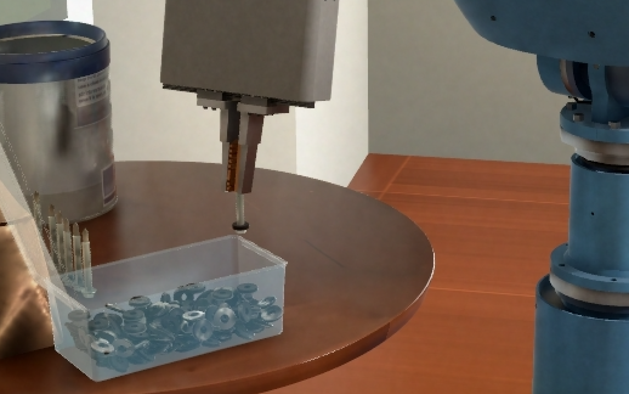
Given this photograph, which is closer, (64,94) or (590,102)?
(64,94)

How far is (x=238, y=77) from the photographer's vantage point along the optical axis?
133.4 cm

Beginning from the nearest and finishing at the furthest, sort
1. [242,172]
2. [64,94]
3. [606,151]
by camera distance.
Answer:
[242,172] < [64,94] < [606,151]

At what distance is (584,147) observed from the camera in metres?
1.655

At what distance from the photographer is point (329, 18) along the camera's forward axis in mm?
1321

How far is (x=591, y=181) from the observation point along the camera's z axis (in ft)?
5.489

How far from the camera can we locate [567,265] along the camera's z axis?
171.8 cm

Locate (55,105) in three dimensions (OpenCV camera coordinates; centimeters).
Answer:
(-22.5, -8.0, 150.4)

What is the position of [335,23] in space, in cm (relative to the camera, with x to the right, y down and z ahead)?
(1.6, -13.2, 133.0)

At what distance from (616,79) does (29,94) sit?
544 millimetres

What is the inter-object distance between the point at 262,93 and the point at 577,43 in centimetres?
35.3

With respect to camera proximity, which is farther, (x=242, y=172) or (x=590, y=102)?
(x=590, y=102)

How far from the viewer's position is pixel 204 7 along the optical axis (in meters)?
1.343

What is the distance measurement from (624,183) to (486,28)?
0.201 meters

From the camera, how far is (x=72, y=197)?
1.537 meters

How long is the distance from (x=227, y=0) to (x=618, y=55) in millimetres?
386

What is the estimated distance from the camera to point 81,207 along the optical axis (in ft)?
5.068
